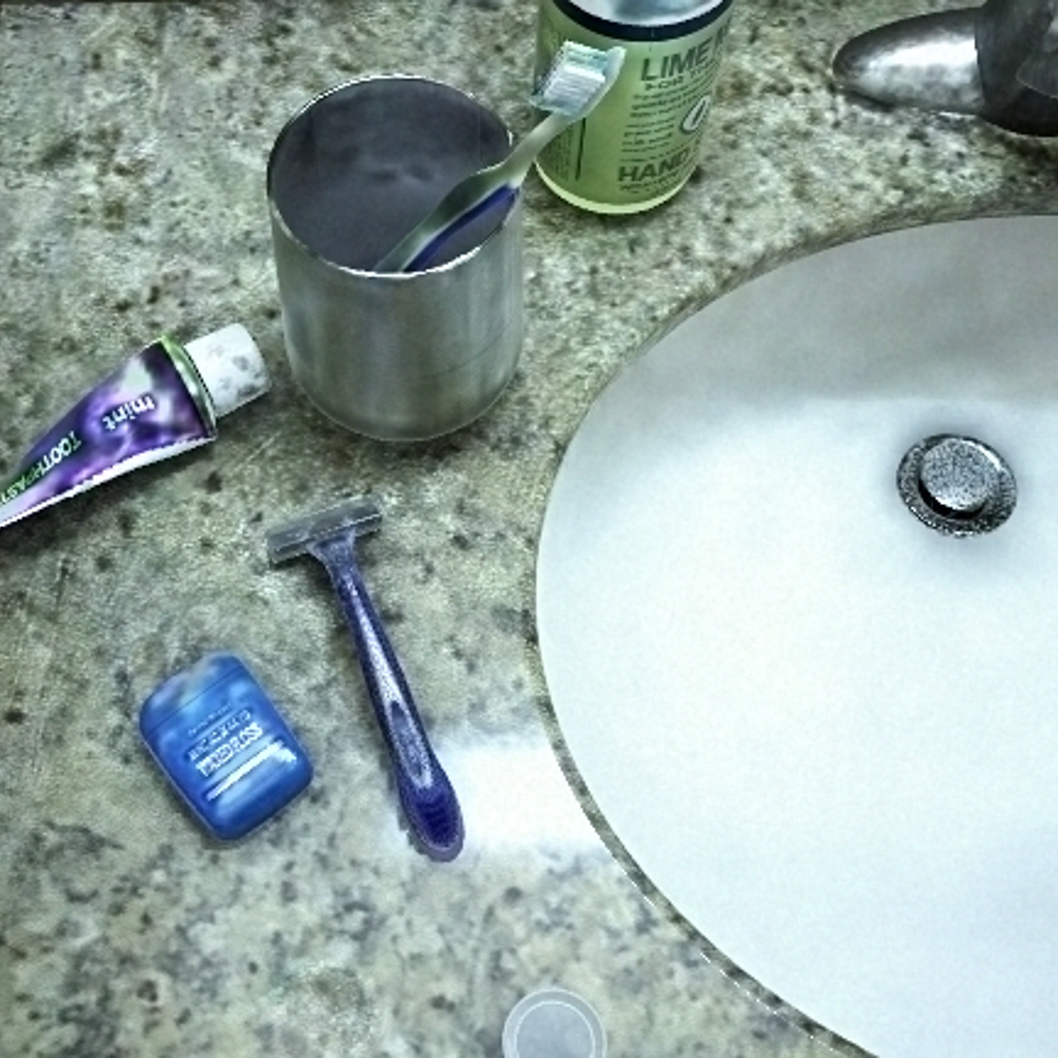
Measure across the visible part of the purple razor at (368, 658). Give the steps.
Physical size: about 12.6 cm
Endpoints: (320, 512), (436, 861)
Size in pixels = sqrt((436 - 320)^2 + (861 - 512)^2) = 368 px
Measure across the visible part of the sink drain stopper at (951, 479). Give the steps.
Physical size: about 3.7 cm
Endpoints: (923, 486), (996, 469)
Size in pixels = sqrt((996 - 923)^2 + (486 - 469)^2) = 75 px
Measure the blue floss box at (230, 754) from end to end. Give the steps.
Physical size: about 5.6 cm
Endpoints: (174, 675), (273, 815)
Size in pixels = sqrt((273 - 174)^2 + (815 - 675)^2) = 171 px
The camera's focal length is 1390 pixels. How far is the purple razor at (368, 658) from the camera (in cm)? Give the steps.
Distance = focal length * physical size / size in pixels = 1390 * 12.6 / 368 = 47.6 cm
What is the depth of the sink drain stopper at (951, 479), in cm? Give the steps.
Distance = focal length * physical size / size in pixels = 1390 * 3.7 / 75 = 68.6 cm
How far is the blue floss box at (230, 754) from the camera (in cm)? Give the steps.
Distance = focal length * physical size / size in pixels = 1390 * 5.6 / 171 = 45.5 cm
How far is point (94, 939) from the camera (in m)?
0.440
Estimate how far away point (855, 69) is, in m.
0.570
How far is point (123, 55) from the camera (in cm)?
59.5
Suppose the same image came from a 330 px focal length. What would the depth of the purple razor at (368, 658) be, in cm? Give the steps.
Distance = focal length * physical size / size in pixels = 330 * 12.6 / 368 = 11.3 cm
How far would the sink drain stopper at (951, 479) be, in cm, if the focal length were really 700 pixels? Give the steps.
Distance = focal length * physical size / size in pixels = 700 * 3.7 / 75 = 34.5 cm
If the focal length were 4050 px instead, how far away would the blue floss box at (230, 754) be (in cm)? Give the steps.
Distance = focal length * physical size / size in pixels = 4050 * 5.6 / 171 = 132.6 cm
